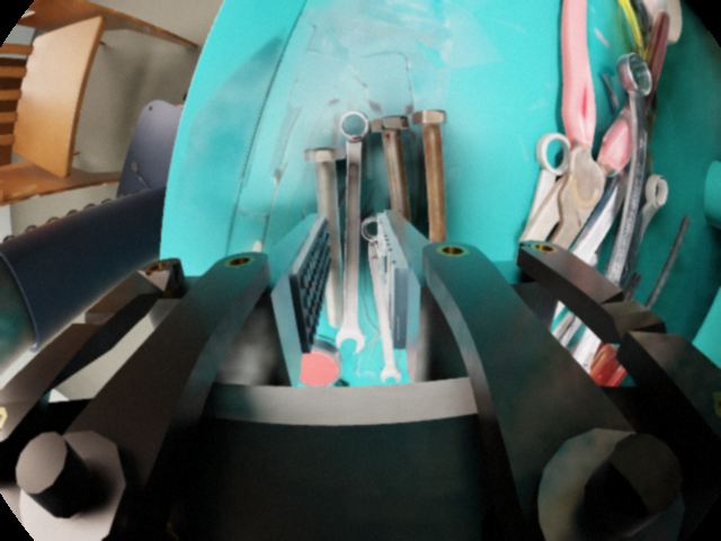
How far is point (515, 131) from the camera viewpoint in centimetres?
13.1

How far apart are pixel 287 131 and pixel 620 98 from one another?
216mm

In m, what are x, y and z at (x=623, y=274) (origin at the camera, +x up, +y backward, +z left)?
(-0.003, -0.153, -0.193)

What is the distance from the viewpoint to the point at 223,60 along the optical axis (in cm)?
11.3

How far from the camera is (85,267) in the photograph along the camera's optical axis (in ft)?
0.927

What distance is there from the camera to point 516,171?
5.48 inches

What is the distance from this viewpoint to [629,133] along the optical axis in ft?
0.358

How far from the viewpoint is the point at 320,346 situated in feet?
0.557

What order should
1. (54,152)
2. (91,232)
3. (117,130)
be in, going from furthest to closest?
1. (117,130)
2. (54,152)
3. (91,232)

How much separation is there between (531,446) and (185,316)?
3.9 cm

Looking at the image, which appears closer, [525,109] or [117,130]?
[525,109]

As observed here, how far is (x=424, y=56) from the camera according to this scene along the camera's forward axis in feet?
0.383

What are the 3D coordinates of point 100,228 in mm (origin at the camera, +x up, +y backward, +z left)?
(66, -325, 405)

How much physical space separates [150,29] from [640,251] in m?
1.214

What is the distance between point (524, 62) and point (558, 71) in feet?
0.081

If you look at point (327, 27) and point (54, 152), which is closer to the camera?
point (327, 27)

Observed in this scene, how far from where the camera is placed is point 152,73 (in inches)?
29.66
